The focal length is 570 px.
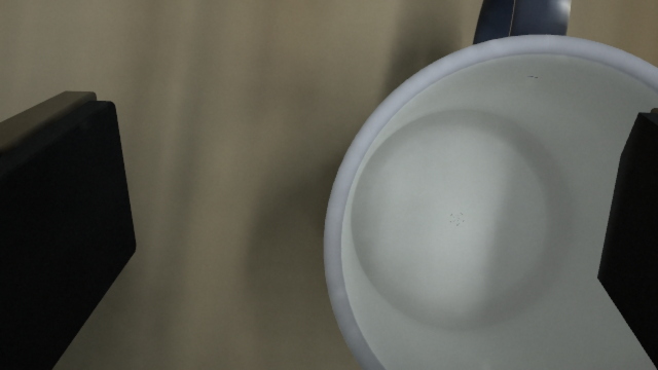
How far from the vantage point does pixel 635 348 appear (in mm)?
120

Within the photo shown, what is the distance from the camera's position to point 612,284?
74 millimetres

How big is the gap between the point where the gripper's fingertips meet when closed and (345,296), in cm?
3.4

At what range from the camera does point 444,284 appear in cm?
18.4

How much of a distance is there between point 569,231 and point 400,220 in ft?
0.172

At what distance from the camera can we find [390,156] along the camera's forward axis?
0.184m

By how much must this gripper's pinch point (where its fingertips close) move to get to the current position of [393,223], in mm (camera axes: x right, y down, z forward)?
(16, 12, 108)

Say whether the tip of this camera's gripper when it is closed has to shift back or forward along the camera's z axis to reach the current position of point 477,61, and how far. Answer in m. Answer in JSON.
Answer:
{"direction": "forward", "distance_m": 0.026}

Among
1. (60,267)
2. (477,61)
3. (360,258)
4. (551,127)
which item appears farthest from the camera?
(360,258)

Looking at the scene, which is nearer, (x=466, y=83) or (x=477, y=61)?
(x=477, y=61)

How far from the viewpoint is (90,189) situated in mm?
68

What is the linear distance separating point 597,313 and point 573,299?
1.6cm

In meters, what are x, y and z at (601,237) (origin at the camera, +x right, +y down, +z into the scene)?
(0.075, 0.014, 0.155)

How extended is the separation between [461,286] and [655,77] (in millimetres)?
99

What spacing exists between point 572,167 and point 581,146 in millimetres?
16

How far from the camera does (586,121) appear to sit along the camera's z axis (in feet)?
0.449

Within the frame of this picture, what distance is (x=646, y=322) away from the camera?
0.066 metres

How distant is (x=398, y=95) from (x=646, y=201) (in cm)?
4.7

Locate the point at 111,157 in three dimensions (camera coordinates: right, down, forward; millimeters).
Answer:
(-28, -4, 73)

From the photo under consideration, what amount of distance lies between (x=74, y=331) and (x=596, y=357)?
0.112m

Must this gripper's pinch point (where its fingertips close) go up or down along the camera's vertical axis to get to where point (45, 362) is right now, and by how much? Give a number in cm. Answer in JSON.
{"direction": "down", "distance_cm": 1.8}

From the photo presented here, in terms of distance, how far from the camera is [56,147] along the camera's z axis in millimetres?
60

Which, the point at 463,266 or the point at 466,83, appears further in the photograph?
the point at 463,266

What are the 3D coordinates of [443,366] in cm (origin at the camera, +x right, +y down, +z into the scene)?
(2.8, 4.4, 13.9)

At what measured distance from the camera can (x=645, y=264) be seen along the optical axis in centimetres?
6.6

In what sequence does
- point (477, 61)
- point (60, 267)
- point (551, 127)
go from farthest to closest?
point (551, 127), point (477, 61), point (60, 267)

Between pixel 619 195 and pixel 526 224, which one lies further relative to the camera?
pixel 526 224
